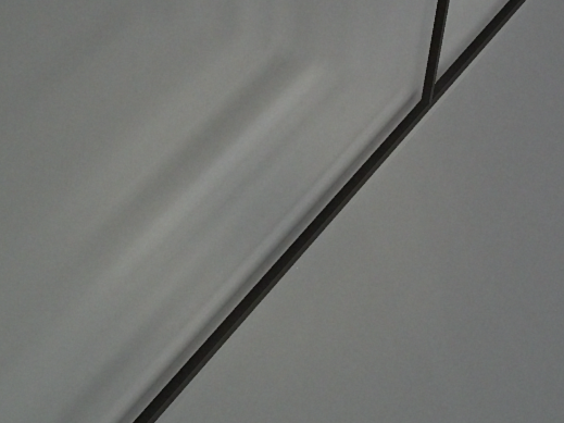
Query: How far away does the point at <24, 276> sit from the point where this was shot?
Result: about 23.4 centimeters
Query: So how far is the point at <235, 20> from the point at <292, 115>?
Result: about 5.5 centimeters
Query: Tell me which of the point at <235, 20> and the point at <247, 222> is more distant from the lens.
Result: the point at <247, 222>
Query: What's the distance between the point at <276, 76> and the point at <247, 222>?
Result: about 4.5 centimeters
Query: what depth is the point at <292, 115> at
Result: about 30.7 centimeters
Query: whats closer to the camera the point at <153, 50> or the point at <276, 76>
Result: the point at <153, 50>
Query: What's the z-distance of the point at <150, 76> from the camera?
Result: about 23.8 centimeters
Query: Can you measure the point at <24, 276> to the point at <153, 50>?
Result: about 4.9 centimeters
